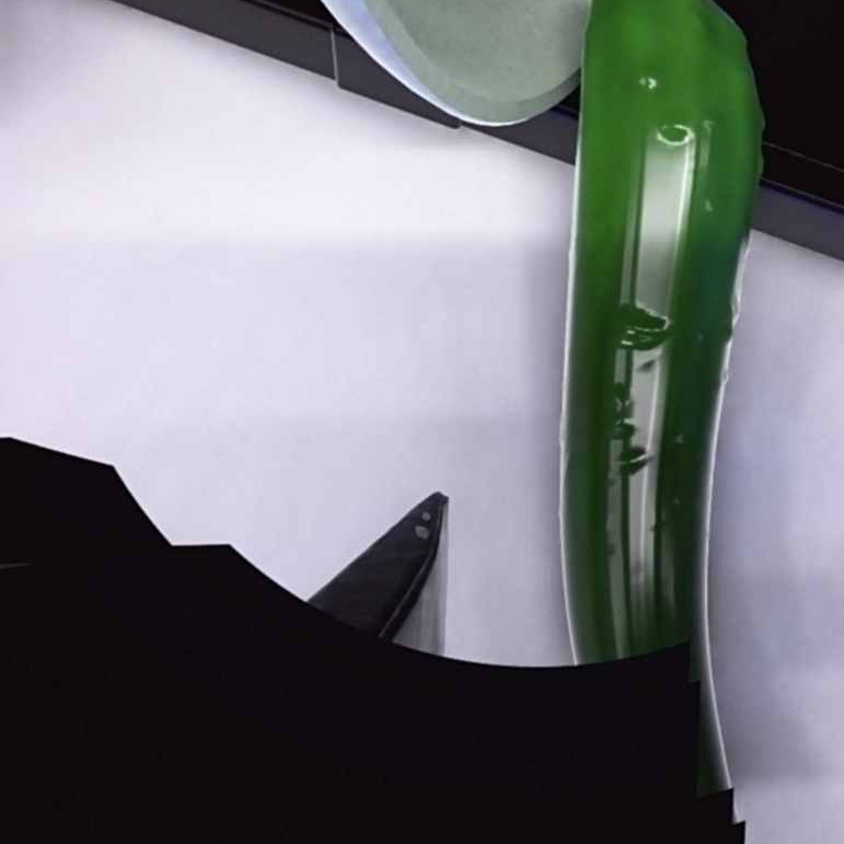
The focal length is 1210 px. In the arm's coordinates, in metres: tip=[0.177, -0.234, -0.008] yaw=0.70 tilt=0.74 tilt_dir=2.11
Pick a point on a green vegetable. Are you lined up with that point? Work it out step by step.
Green vegetable: pixel (662, 399)
Spot straight below the gripper: (596, 593)
Offset right in the picture ≈ 0.009 m
Offset up in the picture ≈ 0.029 m
Picture right, in the arm's axes = (cos(yaw), sin(yaw)) = (cos(0.70), sin(0.70)) = (0.765, 0.644)
Picture up, in the arm's axes = (-sin(yaw), cos(yaw)) = (-0.644, 0.765)
Move = offset right × picture right + offset up × picture up = 0.009 × (0.765, 0.644) + 0.029 × (-0.644, 0.765) = (-0.012, 0.028) m
Target = tip + move = (0.177, -0.234) + (-0.012, 0.028) = (0.165, -0.206) m
Distance to move = √((-0.012)² + 0.028²) = 0.030 m
Lined up (within 0.02 m)? 0.030 ≥ 0.02, so no
